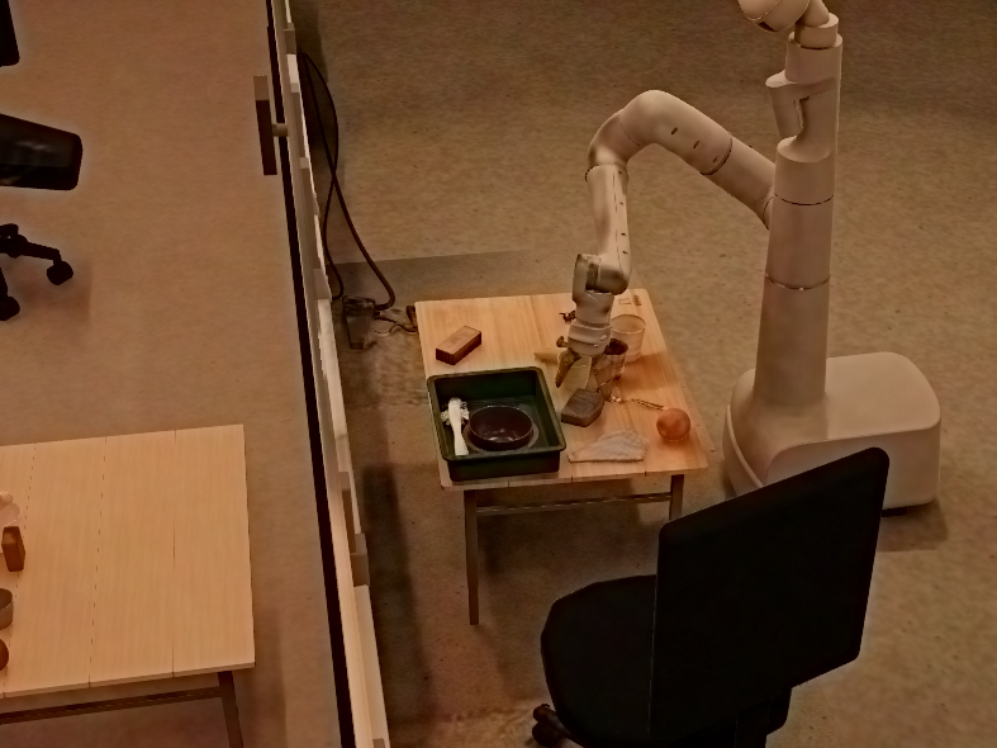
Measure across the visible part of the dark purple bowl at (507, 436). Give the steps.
Physical size ≈ 14.2 cm
Opposite edges: (468, 428), (533, 428)
Size in pixels = 533 - 468 = 65 px
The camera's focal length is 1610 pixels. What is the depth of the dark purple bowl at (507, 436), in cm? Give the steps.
Distance from the camera = focal length × physical size / size in pixels = 1610 × 14.2 / 65 = 351.7 cm
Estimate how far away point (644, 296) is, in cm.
415.5
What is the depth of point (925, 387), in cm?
411.5
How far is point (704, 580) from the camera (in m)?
2.504
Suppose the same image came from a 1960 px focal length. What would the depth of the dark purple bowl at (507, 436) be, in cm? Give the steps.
Distance from the camera = focal length × physical size / size in pixels = 1960 × 14.2 / 65 = 428.2 cm
